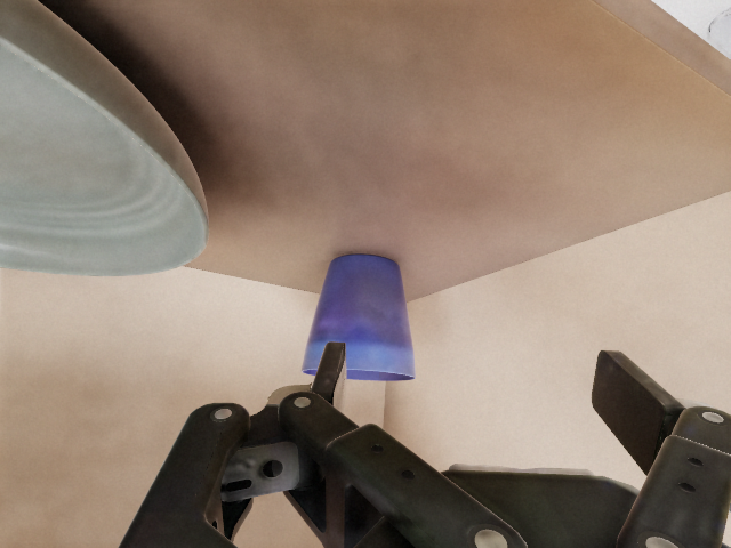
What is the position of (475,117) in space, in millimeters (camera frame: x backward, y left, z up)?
(-164, -40, 58)

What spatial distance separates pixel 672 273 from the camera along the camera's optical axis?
213mm

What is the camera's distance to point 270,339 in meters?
0.385

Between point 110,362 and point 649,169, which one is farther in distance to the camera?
point 110,362

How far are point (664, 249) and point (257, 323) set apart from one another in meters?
0.294

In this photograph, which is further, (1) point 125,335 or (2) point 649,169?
(1) point 125,335

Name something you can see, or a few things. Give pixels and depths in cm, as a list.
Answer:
- blue cup [366, 317]: 27.9 cm

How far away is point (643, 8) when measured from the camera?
0.428 ft

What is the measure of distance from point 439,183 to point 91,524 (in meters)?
0.314

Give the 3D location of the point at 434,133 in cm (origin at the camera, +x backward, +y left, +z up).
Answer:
(-17.5, -2.7, 5.5)

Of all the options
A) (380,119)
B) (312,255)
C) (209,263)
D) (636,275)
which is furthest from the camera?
(209,263)

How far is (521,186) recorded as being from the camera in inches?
8.22

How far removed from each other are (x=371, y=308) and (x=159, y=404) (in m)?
0.182

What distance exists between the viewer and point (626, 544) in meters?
0.068

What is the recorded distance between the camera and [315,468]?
0.113 m

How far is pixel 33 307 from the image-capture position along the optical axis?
1.026ft

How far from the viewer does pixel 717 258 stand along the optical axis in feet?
0.647

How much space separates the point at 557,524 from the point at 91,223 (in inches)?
10.76
